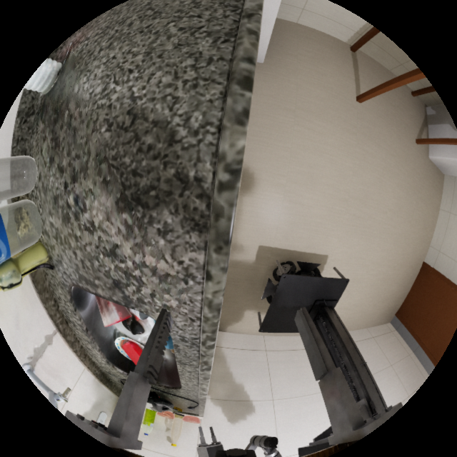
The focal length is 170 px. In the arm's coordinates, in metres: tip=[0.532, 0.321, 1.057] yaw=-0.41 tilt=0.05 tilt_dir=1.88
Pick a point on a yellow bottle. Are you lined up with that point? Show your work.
Yellow bottle: pixel (39, 256)
Spot straight below the gripper: (233, 190)
Error right in the image ≈ -0.436 m
Error up in the image ≈ -0.031 m
Image right, in the arm's axes = (cos(yaw), sin(yaw)) = (cos(-0.41), sin(-0.41)) = (0.917, -0.399)
Image up, in the arm's axes = (-sin(yaw), cos(yaw)) = (0.399, 0.917)
Move = error right · image right + error up · image up = -0.436 · (0.917, -0.399) + (-0.031) · (0.399, 0.917) = (-0.412, 0.146) m
New position = tip + move = (0.532, 0.321) + (-0.412, 0.146) = (0.120, 0.467) m
Length of the move = √((-0.412)² + 0.146²) = 0.437 m
Lined up (within 0.02 m)? 0.437 ≥ 0.02, so no
